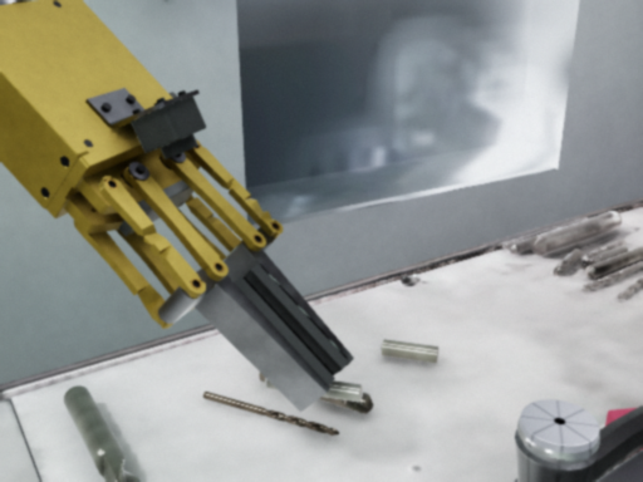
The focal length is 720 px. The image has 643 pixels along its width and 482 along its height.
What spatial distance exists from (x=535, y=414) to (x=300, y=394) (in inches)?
4.60

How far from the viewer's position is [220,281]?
0.336 meters

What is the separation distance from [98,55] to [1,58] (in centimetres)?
5.4

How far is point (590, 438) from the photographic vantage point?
0.842 ft

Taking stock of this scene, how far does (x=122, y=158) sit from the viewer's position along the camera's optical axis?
0.339 meters

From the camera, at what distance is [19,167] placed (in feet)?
1.094

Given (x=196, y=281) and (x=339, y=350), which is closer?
(x=196, y=281)

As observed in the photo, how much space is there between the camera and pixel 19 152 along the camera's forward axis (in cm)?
33.0

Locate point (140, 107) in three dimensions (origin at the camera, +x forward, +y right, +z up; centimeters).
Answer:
(35.7, -9.0, 6.6)

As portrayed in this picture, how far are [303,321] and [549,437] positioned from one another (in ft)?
0.451

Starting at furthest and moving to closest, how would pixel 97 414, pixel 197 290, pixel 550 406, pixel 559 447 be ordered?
pixel 97 414 > pixel 197 290 > pixel 550 406 > pixel 559 447

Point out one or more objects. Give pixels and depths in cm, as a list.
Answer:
- grey metal rod [618, 274]: 55.2 cm
- short steel rod [411, 349]: 44.6 cm
- collet [561, 447]: 25.4 cm

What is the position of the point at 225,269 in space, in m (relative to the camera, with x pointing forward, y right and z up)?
(0.336, -0.045, -0.013)

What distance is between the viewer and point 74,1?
0.378m

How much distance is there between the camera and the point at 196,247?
1.090 ft

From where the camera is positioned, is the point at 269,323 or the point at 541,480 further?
the point at 269,323

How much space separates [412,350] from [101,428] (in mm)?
188

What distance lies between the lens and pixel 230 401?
1.335 feet
